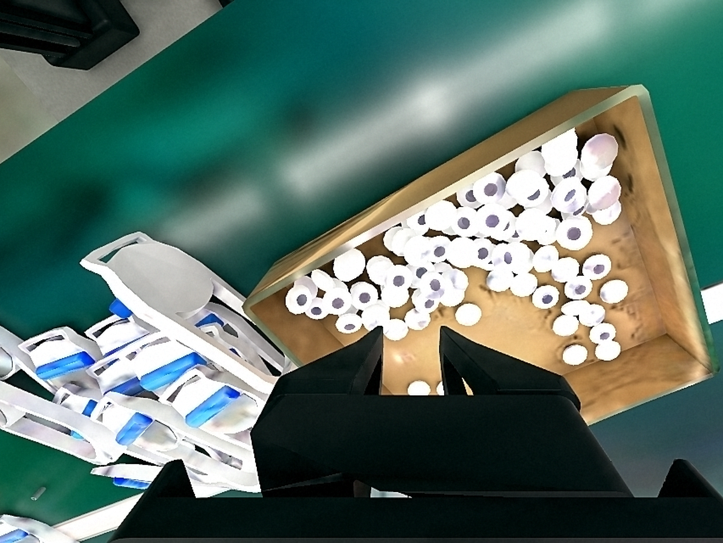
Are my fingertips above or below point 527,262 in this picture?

In the picture, the fingertips are below point 527,262.

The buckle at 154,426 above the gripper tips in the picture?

No.

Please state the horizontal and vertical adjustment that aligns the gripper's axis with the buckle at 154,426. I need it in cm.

Move the gripper 18.4 centimeters to the left and 10.6 centimeters down.

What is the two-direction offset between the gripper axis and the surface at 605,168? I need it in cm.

The in-plane displacement from the gripper axis to the surface at 605,168 amounts to 11.1 centimeters to the right and 7.3 centimeters up.

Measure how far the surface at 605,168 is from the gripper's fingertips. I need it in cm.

The gap is 14.6 centimeters.

